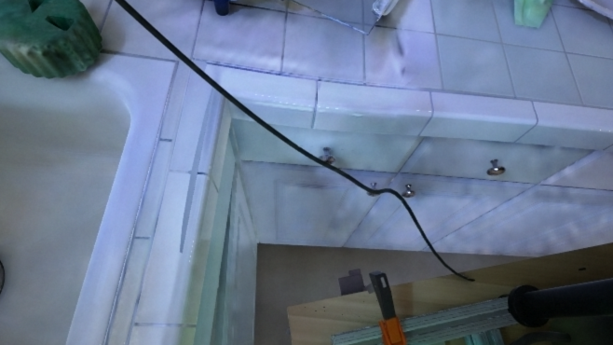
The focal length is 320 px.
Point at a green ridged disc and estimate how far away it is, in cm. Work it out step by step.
Pixel: (21, 24)
Edges: (9, 61), (79, 0)
Span in pixels = √((79 - 9)² + (61 - 0)²) = 93 px
Actual span ≈ 9.7 cm
Distance = focal length × actual span / span in pixels = 320 × 9.7 / 93 = 33.4 cm
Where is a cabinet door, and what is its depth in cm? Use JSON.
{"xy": [505, 226], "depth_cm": 92.4}
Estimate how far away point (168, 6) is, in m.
0.424
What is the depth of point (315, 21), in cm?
45.5
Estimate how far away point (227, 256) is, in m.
0.531
